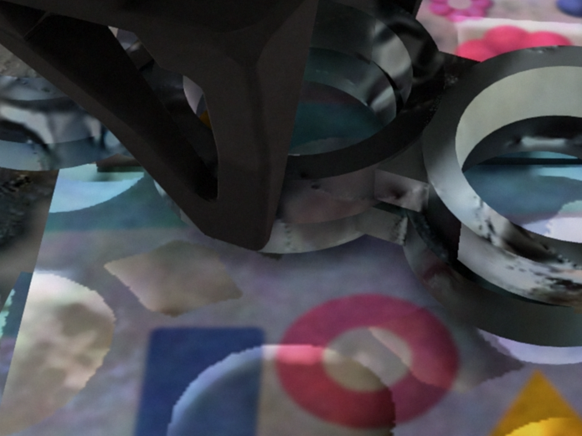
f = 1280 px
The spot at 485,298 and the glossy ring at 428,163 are 2.7 centimeters apart.
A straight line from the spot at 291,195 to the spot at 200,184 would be 1.7 centimeters long.
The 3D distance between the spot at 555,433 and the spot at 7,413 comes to 10.6 centimeters.
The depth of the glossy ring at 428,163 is 24.0 centimeters.
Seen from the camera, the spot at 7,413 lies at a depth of 25.2 centimeters.
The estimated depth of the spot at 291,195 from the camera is 24.1 centimeters.
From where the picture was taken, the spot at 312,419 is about 24.6 centimeters away.
